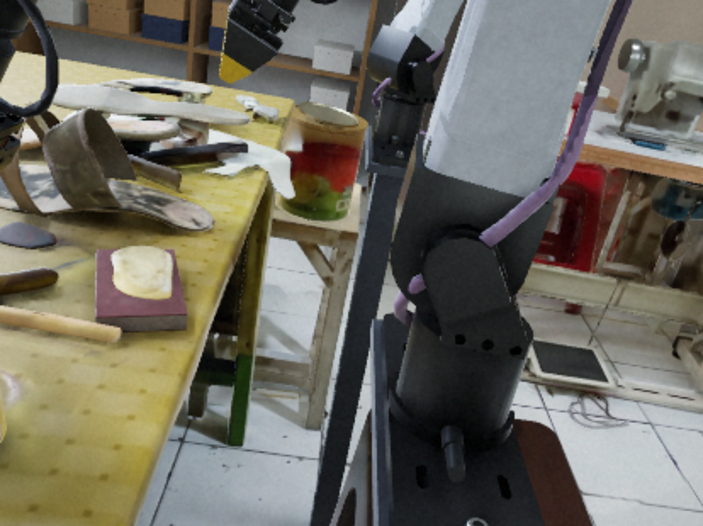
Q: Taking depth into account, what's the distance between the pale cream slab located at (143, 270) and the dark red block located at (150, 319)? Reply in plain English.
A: Straight-line distance, the pale cream slab located at (143, 270) to the dark red block located at (150, 319): 0.057 metres.
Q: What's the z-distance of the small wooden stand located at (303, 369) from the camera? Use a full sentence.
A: In this image, the depth of the small wooden stand located at (303, 369) is roughly 1.582 metres.
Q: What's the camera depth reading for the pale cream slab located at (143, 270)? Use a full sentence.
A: From where the picture was taken, the pale cream slab located at (143, 270) is about 0.463 metres away.
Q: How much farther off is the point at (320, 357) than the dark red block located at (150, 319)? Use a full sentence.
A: Seen from the camera, the point at (320, 357) lies further off than the dark red block located at (150, 319) by about 0.976 metres.
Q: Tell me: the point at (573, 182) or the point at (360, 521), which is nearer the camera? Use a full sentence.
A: Weighing the point at (573, 182) against the point at (360, 521) for camera distance, the nearer is the point at (360, 521).
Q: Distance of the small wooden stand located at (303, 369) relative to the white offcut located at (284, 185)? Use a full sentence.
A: A straight line from the white offcut located at (284, 185) to the small wooden stand located at (303, 369) would be 0.861 metres long.
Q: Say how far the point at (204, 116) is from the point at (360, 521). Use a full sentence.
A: The real-world distance between the point at (204, 116) and the point at (360, 521) is approximately 0.509 metres.
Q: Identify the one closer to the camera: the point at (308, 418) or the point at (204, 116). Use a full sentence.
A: Between the point at (308, 418) and the point at (204, 116), the lens is nearest to the point at (204, 116).
